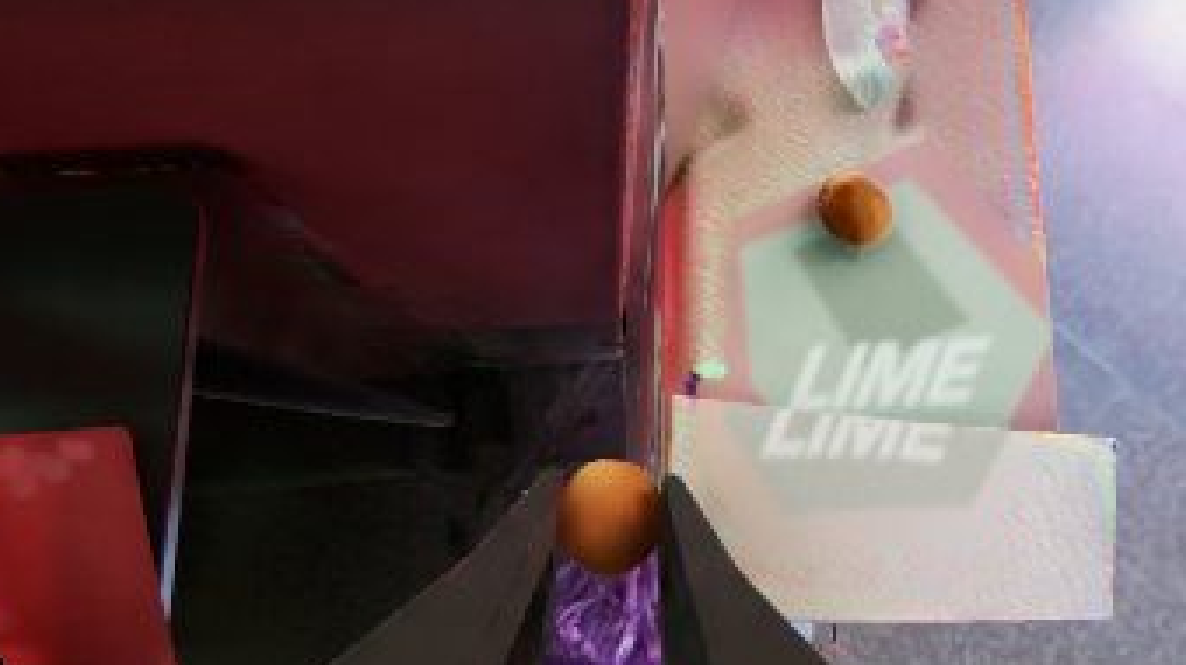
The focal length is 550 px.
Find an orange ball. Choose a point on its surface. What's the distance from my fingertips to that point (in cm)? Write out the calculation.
Where the fingertips would meet: at (612, 497), depth ≈ 10.8 cm
Orange ball: at (603, 544), depth ≈ 9.9 cm
Ahead = object depth − fingertip depth = 9.9 − 10.8 = -0.9 cm
Right of the fingertips ≈ -0.1 cm
Down from the fingertips ≈ 0.6 cm
Straight-line distance = √(ahead² + right² + down²) = √((-0.9)² + (-0.1)² + 0.6²) = 1.1 cm
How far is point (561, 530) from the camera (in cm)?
10.0
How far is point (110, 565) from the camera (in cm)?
20.2
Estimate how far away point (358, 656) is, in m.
0.053
